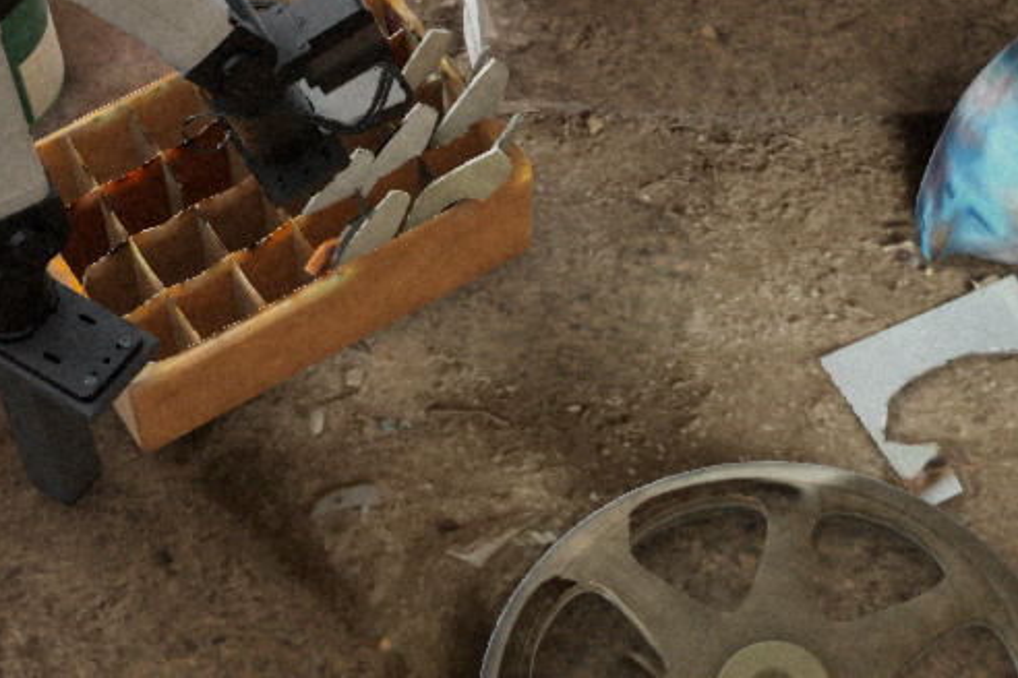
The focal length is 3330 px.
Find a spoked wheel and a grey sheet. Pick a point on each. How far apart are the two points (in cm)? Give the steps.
Spoked wheel: at (708, 639), depth ≈ 243.5 cm
Grey sheet: at (932, 478), depth ≈ 255.7 cm
Offset across the image ≈ 21.3 cm
Depth offset = 255.7 − 243.5 = 12.2 cm
Distance = √(offset across the image² + depth offset²) = √(21.3² + 12.2²) = 24.5 cm
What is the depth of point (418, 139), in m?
2.624
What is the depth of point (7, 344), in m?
2.413
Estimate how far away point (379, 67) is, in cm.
236.6
